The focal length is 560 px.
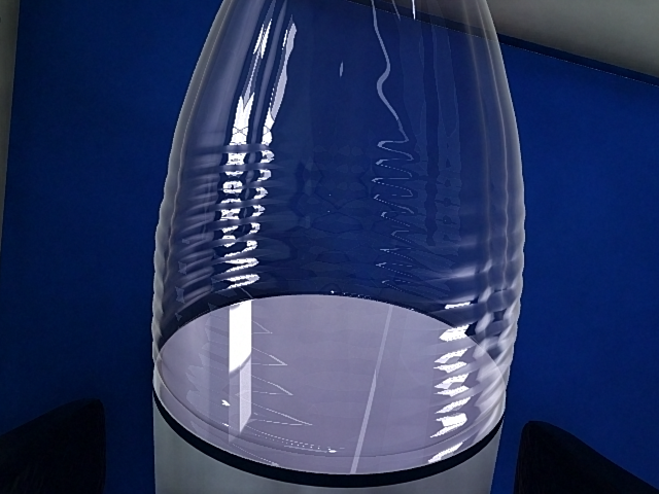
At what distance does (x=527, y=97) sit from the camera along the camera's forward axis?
0.396ft

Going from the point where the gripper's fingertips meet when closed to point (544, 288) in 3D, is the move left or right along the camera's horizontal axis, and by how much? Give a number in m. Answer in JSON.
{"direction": "right", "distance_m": 0.055}

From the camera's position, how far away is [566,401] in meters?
0.144

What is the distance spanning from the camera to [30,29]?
0.374ft

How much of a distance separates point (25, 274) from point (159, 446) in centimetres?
6.3

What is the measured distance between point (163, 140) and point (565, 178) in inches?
3.56

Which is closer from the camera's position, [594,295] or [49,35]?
[49,35]

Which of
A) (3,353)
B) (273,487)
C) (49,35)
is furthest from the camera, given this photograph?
(3,353)

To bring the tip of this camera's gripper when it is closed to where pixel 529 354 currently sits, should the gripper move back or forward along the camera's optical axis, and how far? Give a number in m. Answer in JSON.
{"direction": "forward", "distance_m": 0.019}

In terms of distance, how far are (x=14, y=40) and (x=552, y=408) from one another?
0.158 meters

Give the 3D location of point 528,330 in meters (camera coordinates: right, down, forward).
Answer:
(0.049, 0.021, 0.137)

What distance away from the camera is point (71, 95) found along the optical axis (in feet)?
0.387

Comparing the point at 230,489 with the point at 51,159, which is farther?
the point at 51,159

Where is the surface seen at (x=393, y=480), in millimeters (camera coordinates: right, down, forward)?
(9, 31, 74)

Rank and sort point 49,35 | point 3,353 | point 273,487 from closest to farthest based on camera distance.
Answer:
1. point 273,487
2. point 49,35
3. point 3,353

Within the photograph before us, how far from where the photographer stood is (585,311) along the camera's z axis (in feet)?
0.447

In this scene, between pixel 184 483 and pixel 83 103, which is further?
pixel 83 103

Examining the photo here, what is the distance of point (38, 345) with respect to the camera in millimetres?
134

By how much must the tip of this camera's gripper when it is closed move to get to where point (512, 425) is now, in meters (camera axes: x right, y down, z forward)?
(0.051, 0.003, 0.025)

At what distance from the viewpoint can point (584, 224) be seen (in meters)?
0.130

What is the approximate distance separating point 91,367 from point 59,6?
8.1 cm

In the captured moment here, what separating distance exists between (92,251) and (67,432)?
0.044 meters

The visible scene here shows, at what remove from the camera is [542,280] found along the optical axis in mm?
133

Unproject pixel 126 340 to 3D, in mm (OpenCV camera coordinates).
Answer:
(-49, 22, 135)

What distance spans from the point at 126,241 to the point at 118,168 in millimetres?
17

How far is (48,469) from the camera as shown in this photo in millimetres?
94

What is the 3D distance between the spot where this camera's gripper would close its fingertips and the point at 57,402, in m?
0.067
